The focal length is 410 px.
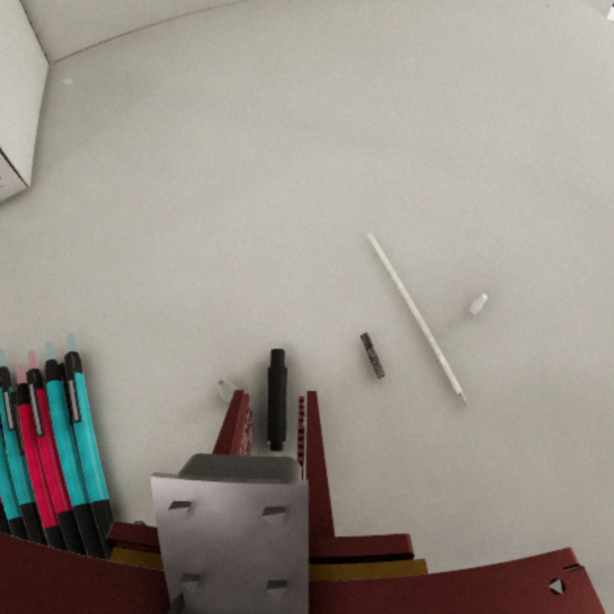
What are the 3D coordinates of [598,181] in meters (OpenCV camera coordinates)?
(0.230, -0.100, 0.256)

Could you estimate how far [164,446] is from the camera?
181 mm

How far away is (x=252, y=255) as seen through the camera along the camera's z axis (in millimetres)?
225

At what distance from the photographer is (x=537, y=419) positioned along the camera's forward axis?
7.24 inches

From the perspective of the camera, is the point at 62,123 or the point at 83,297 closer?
the point at 83,297

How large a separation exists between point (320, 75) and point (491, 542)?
0.341m

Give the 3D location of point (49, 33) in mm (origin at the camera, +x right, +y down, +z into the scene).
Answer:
(-274, -293, 307)

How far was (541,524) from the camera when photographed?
0.161m

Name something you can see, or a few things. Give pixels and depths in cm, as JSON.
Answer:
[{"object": "turquoise pen", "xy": [76, 395], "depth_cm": 17.8}, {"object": "pink pen", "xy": [29, 425], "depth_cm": 17.4}]

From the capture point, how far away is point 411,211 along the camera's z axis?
23.8 cm

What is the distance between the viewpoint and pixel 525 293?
0.214m

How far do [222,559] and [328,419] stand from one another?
0.128 metres

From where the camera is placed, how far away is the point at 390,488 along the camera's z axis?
0.566 ft

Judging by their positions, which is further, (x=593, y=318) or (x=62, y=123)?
(x=62, y=123)

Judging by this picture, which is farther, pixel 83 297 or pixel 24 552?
pixel 83 297

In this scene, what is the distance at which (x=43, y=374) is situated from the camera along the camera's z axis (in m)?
0.195

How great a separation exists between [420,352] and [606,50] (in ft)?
1.749
